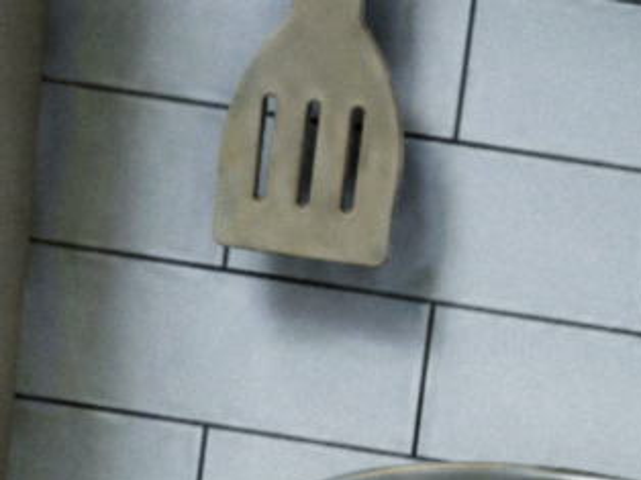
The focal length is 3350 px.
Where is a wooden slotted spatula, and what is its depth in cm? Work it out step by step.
Location: (307, 48)
Edge pixels: (226, 114), (403, 139)
Span in pixels = sqrt((403 - 226)^2 + (139 - 114)^2) = 179 px
Actual span ≈ 3.9 cm
Depth = focal length * actual span / span in pixels = 3350 * 3.9 / 179 = 73.0 cm
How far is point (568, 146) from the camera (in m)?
0.750
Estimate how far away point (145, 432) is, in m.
0.779
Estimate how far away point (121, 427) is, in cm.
77.9
